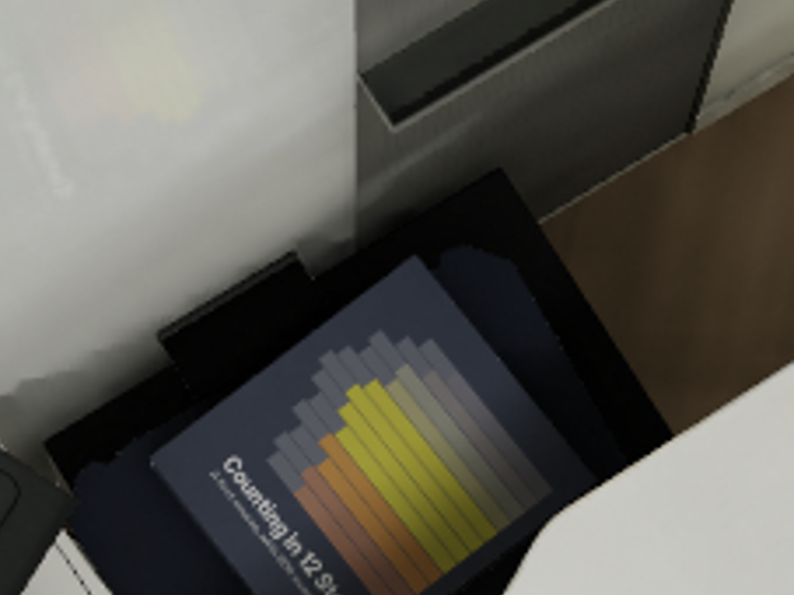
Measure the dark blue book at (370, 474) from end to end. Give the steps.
Actual size ≈ 23.6 cm
Edge pixels: (238, 576), (507, 369)
Apparent size = √((507 − 238)² + (576 − 369)²) = 339 px
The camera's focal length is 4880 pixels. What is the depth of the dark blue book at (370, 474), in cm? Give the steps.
Depth = focal length × actual size / apparent size = 4880 × 23.6 / 339 = 339.7 cm
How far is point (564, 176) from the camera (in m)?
3.810
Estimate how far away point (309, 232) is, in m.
3.453
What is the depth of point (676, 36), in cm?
353.9
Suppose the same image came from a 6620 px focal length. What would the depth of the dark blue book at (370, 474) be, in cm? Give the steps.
Depth = focal length × actual size / apparent size = 6620 × 23.6 / 339 = 460.9 cm
